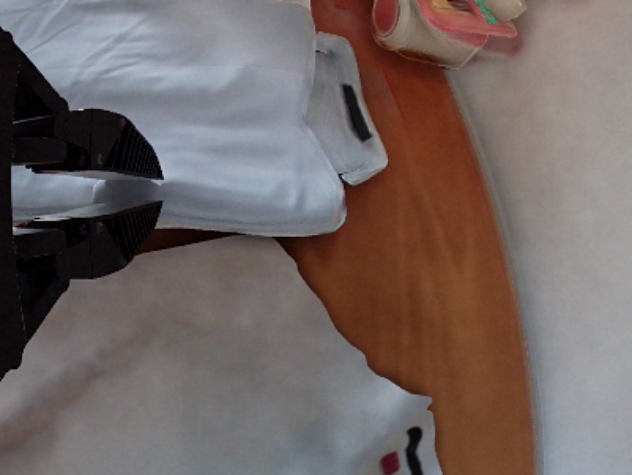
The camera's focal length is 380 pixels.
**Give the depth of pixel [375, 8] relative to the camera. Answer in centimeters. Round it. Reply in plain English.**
33 cm.

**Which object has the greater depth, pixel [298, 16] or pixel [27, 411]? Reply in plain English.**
The more distant is pixel [298, 16].

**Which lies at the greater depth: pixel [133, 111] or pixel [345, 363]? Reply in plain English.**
Pixel [345, 363] is further away.

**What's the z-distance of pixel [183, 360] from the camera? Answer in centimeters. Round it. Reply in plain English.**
Somewhere near 21 cm.

